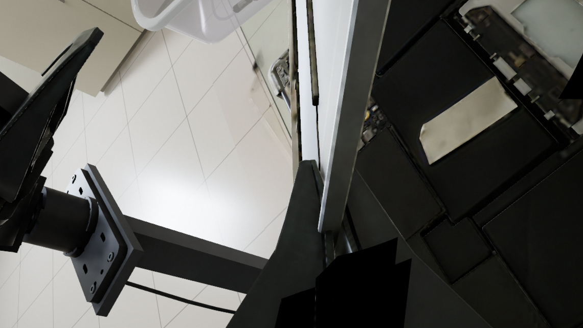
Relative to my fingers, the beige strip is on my right.
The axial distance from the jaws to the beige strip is 146 millimeters.
